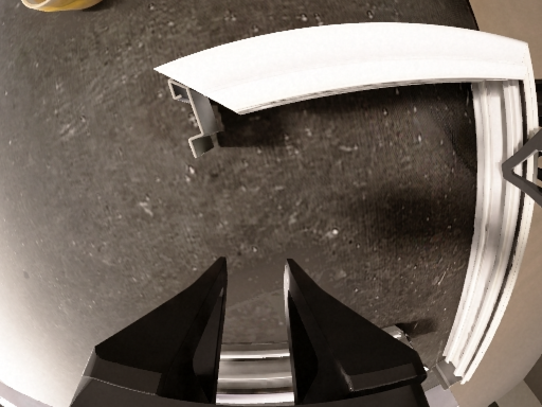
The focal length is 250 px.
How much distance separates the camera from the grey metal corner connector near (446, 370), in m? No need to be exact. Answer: 0.30 m
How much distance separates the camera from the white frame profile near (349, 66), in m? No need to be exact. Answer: 0.11 m
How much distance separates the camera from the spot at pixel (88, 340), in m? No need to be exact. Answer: 0.27 m
